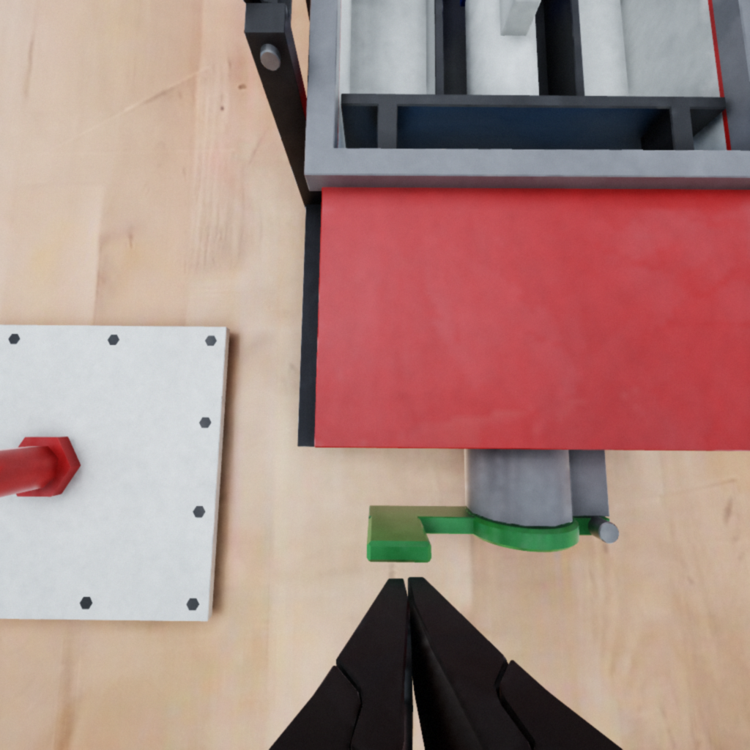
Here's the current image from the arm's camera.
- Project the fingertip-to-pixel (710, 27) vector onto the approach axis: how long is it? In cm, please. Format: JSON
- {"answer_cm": 1.5}
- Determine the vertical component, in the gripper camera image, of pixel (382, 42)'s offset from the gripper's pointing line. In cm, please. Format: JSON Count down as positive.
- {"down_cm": -19.9}
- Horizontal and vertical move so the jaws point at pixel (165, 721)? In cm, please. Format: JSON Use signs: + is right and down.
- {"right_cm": -10.0, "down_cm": 9.7}
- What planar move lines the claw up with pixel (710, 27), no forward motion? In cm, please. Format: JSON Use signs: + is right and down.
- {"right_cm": 9.8, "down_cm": -16.6}
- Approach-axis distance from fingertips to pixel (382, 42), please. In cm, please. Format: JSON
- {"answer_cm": 5.1}
